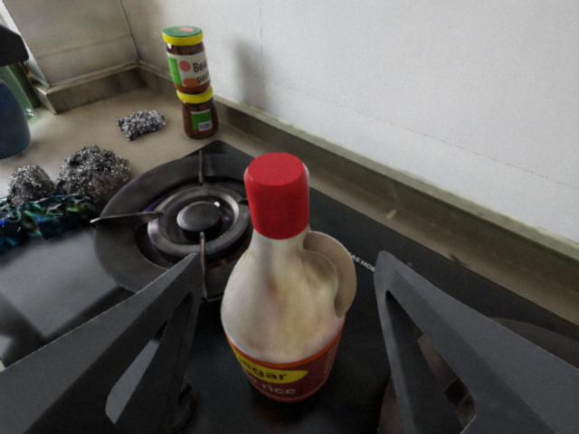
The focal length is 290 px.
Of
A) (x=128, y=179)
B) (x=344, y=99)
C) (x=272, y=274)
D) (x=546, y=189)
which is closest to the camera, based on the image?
(x=272, y=274)

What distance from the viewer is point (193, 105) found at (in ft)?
1.750

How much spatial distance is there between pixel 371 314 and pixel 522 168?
241mm

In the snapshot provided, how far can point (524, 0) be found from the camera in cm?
26.2

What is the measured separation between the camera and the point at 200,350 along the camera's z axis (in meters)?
0.294

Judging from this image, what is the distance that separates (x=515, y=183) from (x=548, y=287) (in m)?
0.137

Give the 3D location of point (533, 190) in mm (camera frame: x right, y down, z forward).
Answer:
(284, -31, 341)

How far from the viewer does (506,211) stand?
0.373m

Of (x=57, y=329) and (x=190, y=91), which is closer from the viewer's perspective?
(x=57, y=329)

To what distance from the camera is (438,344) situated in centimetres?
7.1

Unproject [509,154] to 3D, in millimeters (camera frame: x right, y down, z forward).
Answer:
(253, -72, 336)

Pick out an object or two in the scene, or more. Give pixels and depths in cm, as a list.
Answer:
- gas burner [115, 216]: 35.0 cm
- red capped bottle [265, 299]: 16.7 cm
- blue green rag [57, 215]: 39.4 cm
- sauce jar [182, 62]: 48.2 cm
- grey steel wool scrubber [89, 175]: 45.7 cm

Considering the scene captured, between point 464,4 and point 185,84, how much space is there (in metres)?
0.414

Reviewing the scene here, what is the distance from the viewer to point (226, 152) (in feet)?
1.771

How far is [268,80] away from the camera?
0.509 metres

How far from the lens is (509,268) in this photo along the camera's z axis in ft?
1.242

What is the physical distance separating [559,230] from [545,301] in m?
0.086

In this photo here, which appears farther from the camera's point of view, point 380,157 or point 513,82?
point 380,157
